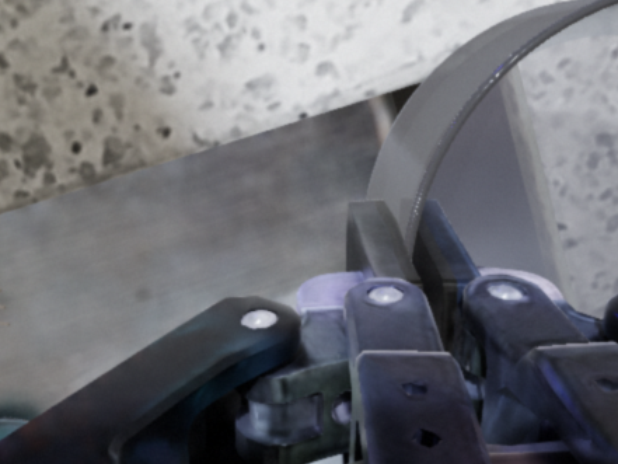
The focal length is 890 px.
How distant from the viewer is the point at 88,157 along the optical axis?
0.223 meters

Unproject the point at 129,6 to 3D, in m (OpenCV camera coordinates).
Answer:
(-0.045, -0.056, 0.217)

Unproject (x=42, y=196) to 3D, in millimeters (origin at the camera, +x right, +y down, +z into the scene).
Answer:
(-68, -9, 223)

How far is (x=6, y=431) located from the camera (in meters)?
0.388

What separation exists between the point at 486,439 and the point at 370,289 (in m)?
0.026

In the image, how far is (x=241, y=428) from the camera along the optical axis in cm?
12.5

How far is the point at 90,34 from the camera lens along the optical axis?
0.217m

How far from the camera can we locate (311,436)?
0.123 metres

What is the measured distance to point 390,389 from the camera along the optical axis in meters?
0.098

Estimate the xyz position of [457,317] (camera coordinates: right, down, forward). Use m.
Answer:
(0.022, 0.013, 0.136)

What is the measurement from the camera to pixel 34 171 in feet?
0.726

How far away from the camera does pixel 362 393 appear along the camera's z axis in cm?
9.8

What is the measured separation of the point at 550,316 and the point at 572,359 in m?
0.018

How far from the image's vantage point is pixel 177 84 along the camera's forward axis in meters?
0.223
